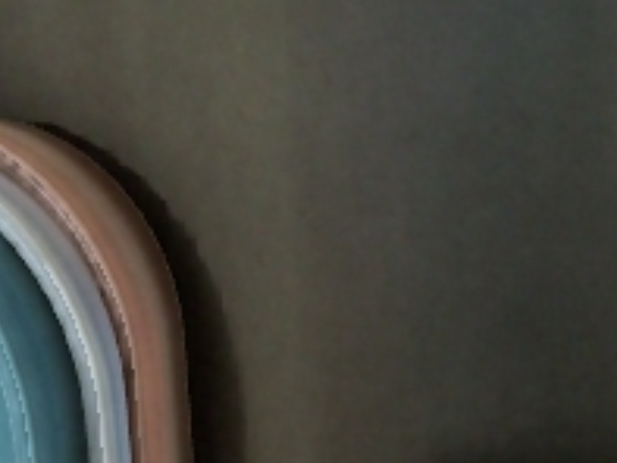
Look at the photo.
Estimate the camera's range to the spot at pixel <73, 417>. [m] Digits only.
0.164
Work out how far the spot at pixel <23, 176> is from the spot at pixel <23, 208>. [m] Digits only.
0.005
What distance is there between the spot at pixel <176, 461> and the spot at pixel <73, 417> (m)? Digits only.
0.022
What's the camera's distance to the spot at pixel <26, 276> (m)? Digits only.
0.162
